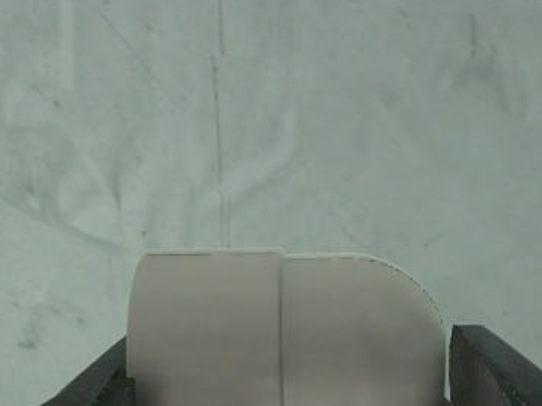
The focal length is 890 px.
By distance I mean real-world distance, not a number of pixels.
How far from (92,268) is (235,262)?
0.177 m

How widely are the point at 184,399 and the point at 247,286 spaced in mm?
18

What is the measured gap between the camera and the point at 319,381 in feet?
0.397

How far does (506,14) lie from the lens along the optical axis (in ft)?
0.686

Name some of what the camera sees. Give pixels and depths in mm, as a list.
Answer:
- white pipe fitting [369, 349]: 121 mm

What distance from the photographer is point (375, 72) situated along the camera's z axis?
0.751 ft

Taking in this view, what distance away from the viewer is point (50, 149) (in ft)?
0.929

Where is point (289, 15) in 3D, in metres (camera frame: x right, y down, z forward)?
(0.005, -0.048, 0.232)

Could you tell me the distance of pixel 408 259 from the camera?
0.814 feet

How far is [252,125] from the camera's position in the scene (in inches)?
9.85

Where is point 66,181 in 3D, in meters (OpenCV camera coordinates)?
(-0.064, -0.007, 0.286)

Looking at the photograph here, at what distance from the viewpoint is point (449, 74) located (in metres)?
0.221

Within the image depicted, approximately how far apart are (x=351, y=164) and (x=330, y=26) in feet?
0.124

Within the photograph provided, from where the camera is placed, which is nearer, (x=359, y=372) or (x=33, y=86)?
(x=359, y=372)

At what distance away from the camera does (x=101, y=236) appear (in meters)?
0.290

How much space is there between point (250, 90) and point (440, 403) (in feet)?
0.439

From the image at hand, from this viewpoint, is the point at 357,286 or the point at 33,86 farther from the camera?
the point at 33,86
